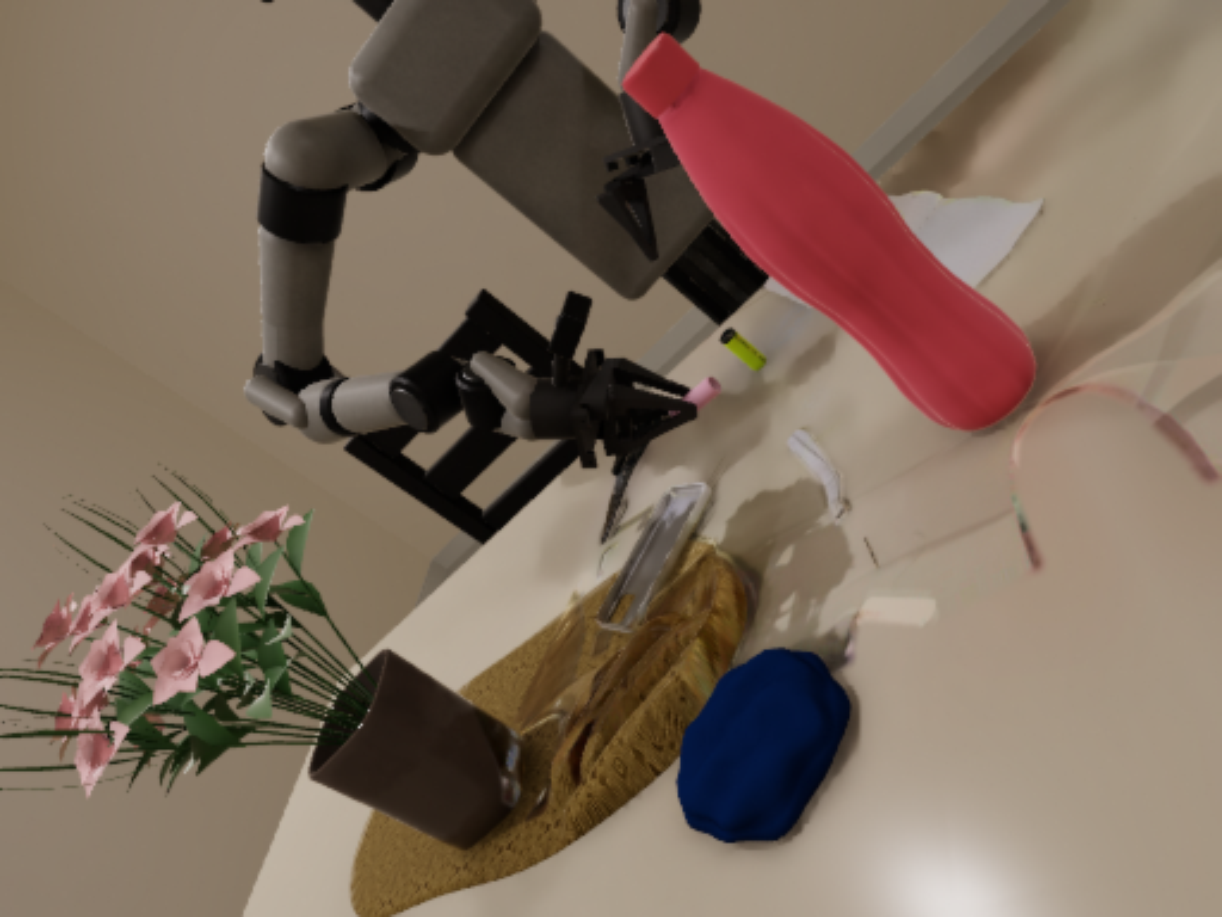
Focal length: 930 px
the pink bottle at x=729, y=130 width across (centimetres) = 7.3
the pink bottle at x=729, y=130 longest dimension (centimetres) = 26.8
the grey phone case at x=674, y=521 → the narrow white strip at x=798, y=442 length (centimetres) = 14.8
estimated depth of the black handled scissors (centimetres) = 100.6
